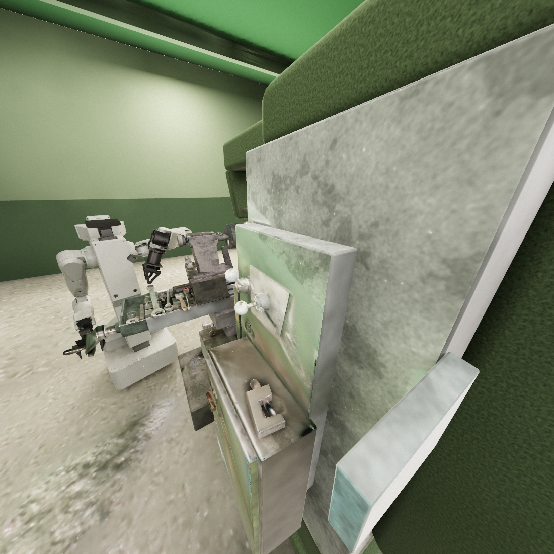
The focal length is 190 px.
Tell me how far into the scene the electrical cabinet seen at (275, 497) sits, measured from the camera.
46.9 cm.
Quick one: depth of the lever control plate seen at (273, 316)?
48.5 cm.
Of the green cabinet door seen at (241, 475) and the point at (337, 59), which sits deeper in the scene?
The green cabinet door seen at (241, 475).
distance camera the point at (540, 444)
31.4 cm.
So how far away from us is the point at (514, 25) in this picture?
20.9 cm.
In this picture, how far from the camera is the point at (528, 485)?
33.4 cm.
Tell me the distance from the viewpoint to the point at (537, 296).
28.6 cm.
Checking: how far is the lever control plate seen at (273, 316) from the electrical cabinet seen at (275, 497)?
43.2 cm.
